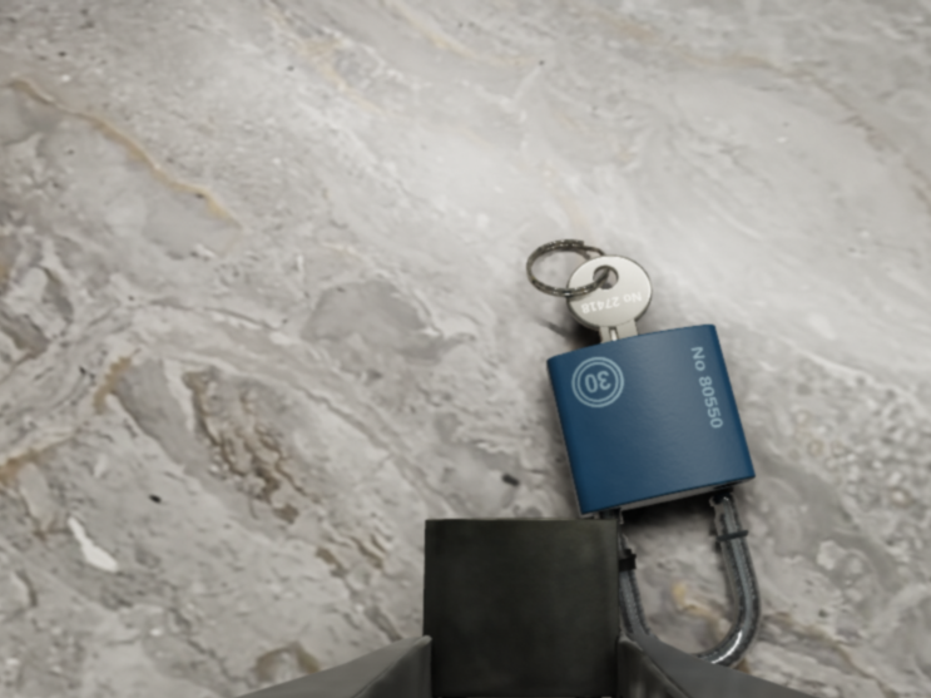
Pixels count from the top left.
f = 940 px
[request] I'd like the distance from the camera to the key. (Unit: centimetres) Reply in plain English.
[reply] The camera sees the key at a depth of 20.7 centimeters.
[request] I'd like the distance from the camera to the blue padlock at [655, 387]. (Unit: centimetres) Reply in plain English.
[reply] The camera sees the blue padlock at [655, 387] at a depth of 19.6 centimeters.
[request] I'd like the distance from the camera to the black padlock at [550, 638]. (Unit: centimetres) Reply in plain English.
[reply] The camera sees the black padlock at [550, 638] at a depth of 15.1 centimeters.
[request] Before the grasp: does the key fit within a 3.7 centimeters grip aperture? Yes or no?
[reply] yes
